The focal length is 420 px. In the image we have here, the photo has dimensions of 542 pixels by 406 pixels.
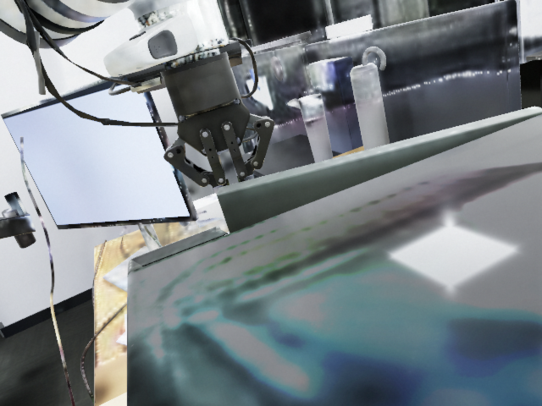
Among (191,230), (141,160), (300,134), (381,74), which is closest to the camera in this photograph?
(141,160)

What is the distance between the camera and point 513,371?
0.520 feet

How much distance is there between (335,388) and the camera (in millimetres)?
173

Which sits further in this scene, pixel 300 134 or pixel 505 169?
pixel 300 134

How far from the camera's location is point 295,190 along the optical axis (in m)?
0.450

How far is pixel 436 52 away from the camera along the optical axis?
1.299m

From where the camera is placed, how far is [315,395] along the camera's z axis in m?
0.173

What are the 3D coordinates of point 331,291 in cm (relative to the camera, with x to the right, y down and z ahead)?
(3.4, 4.9, 23.6)

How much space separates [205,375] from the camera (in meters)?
0.201

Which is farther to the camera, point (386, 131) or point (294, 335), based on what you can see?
point (386, 131)

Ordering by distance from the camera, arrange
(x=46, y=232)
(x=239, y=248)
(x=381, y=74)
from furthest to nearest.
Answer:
(x=381, y=74) → (x=46, y=232) → (x=239, y=248)

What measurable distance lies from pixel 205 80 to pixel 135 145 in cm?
67.3

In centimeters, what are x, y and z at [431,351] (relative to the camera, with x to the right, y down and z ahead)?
(6.8, 6.3, 17.8)

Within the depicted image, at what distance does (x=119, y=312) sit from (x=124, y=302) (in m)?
0.042

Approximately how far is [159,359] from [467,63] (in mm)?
1262

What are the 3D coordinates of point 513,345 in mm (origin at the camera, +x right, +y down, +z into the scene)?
(97, 57, 170)

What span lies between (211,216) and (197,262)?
3.499 feet

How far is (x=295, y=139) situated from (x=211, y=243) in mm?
2062

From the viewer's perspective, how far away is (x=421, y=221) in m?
0.283

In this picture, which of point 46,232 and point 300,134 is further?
point 300,134

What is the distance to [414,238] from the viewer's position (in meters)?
0.265

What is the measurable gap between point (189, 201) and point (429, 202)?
82.1 cm

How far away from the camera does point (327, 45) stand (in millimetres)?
1864
